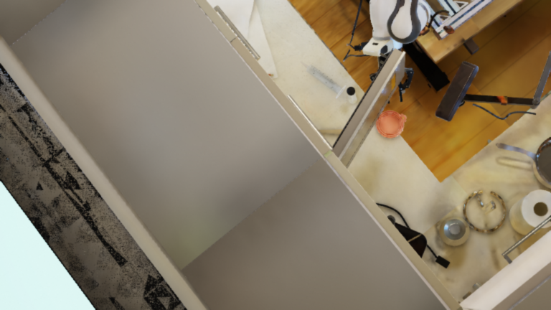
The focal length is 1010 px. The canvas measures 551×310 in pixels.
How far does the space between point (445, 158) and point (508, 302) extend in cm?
239.2

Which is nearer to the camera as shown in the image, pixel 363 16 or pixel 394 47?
pixel 394 47

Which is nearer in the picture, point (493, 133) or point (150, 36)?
point (150, 36)

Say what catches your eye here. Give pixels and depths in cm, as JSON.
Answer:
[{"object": "round lid", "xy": [389, 128], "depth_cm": 337.0}, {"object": "open metal ring", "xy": [476, 194], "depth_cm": 329.6}, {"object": "metallic flared container", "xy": [454, 227], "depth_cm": 313.5}]

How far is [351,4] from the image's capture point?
4.389 metres

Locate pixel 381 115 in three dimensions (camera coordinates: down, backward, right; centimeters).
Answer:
(-13.3, -337.8, 35.4)

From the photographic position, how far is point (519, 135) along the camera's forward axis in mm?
3321

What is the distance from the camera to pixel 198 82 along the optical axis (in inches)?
79.14

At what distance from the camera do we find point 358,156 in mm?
3373

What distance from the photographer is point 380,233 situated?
75.88 inches

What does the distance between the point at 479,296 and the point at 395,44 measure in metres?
0.913

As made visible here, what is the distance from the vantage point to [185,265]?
1.960 metres

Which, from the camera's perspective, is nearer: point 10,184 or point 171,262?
point 10,184

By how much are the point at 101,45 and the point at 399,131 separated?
1.528 m

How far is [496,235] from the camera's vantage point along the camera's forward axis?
3.285 meters

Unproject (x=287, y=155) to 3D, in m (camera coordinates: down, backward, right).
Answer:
(0.001, -1.969, 0.023)

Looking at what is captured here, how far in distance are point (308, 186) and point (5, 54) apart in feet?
2.142

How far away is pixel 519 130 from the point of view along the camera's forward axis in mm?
3324
